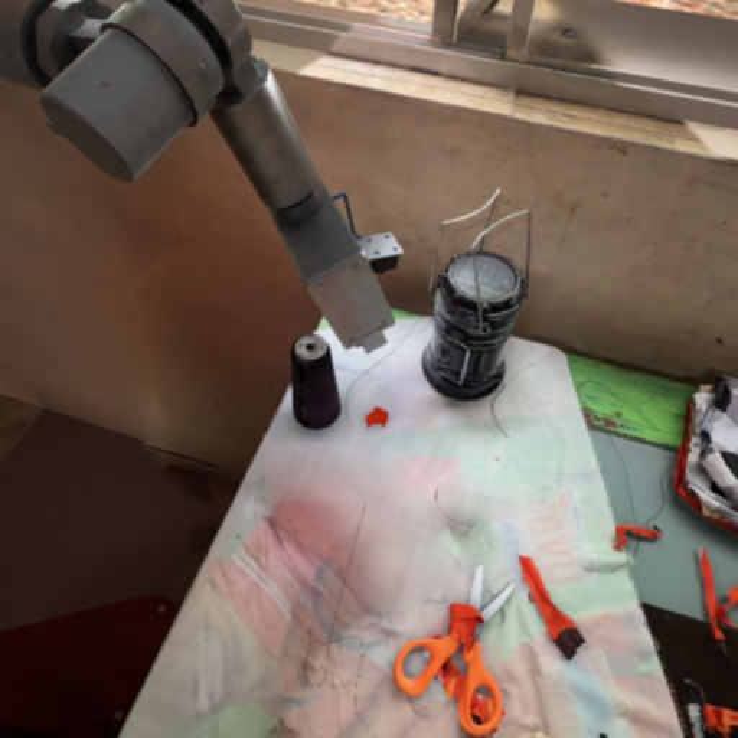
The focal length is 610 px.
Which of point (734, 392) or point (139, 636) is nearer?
point (734, 392)

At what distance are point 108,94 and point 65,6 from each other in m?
0.093

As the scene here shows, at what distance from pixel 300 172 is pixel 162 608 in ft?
2.821

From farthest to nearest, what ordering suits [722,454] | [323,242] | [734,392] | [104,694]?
[104,694] → [734,392] → [722,454] → [323,242]

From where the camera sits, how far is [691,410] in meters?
0.649

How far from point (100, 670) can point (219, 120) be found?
3.026 feet

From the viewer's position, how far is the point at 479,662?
50.9 centimetres

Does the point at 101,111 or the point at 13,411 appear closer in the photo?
the point at 101,111

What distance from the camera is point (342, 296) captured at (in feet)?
1.354

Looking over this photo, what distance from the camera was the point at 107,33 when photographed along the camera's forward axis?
0.287 meters

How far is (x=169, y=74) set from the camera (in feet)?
0.946

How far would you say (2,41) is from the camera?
348 millimetres

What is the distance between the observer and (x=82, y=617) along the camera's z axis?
39.26 inches

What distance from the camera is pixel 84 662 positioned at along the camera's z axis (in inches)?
37.76

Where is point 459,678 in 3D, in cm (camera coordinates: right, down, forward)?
(7.5, 25.6, 50.7)

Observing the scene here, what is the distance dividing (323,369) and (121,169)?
0.298m

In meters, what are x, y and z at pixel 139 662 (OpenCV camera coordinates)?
(-0.361, 0.460, 0.960)
